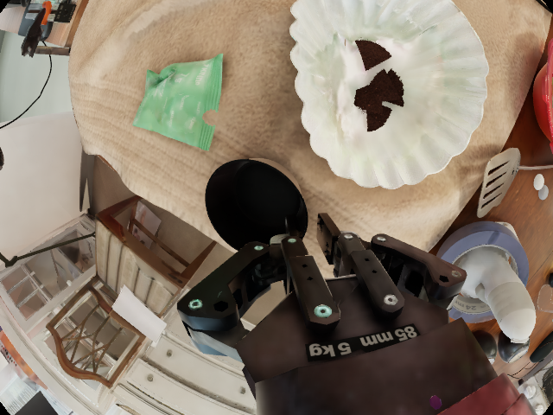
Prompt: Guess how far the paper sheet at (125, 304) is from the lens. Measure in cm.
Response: 90 centimetres.

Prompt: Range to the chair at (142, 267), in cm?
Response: 81 centimetres.

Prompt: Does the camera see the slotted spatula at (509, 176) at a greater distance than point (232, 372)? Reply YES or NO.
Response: NO.

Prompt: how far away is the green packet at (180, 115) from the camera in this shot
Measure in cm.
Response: 19 centimetres.

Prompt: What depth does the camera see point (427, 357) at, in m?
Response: 0.03 metres.

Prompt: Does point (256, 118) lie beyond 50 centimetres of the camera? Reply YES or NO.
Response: NO.

